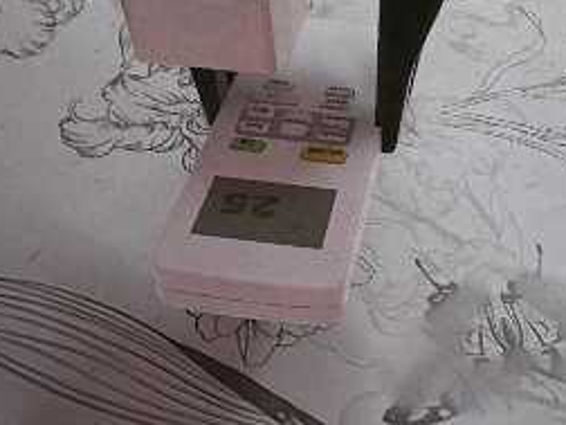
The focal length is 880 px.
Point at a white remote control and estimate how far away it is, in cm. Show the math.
Location: (268, 216)
Edges: (202, 149), (372, 188)
Span in the image = √((372 - 202)² + (188 - 149)²) = 174 px
True span ≈ 5.2 cm
Depth = focal length · true span / span in the image = 880 · 5.2 / 174 = 26.3 cm
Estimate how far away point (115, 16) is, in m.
0.41
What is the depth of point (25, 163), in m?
0.34
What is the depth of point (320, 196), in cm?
24.8
